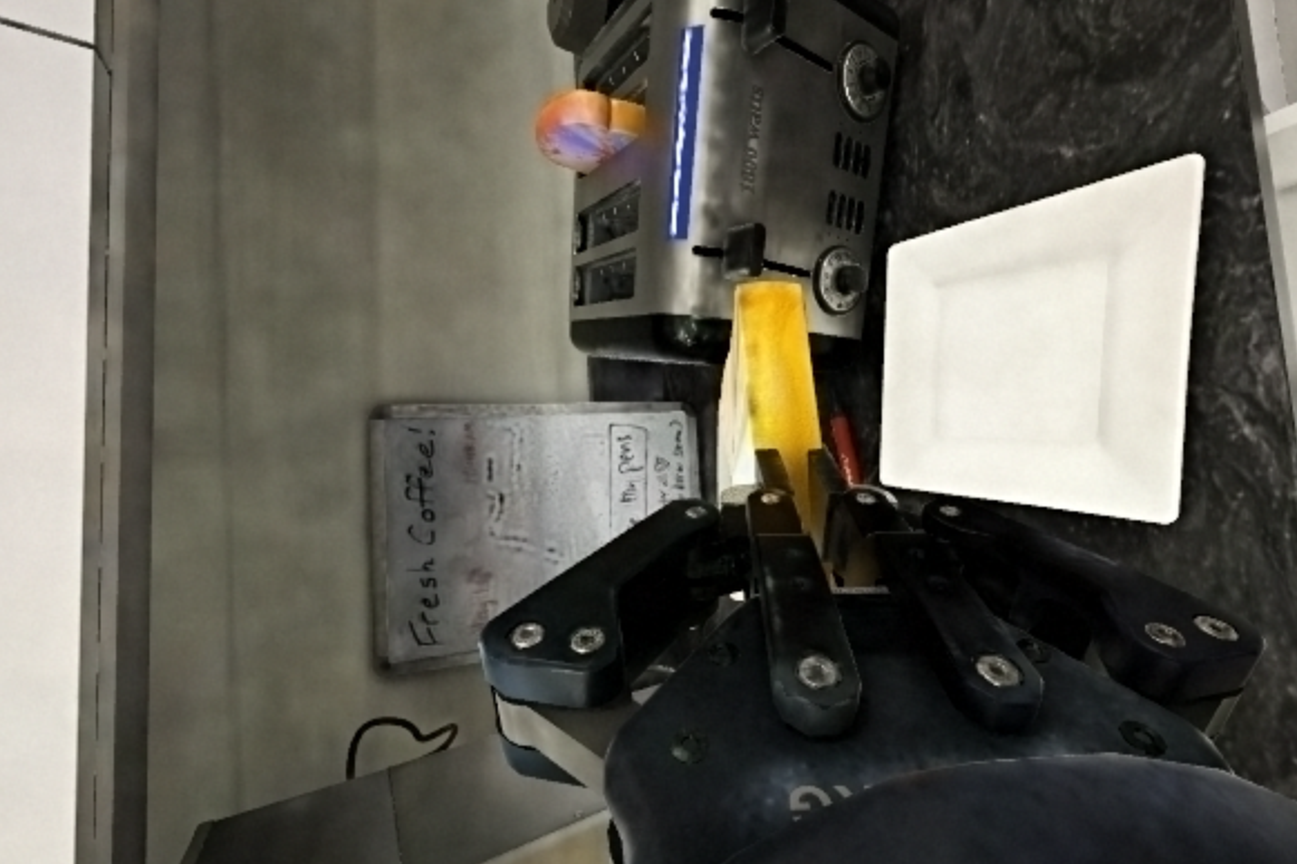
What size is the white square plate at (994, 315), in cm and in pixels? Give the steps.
Physical size ≈ 18.1 cm
Edge pixels: (1024, 504), (1047, 198)
Size in pixels = sqrt((1047 - 1024)^2 + (504 - 198)^2) = 307 px
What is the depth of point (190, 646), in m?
0.47
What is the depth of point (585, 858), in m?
0.32
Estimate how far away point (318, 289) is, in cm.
54.2
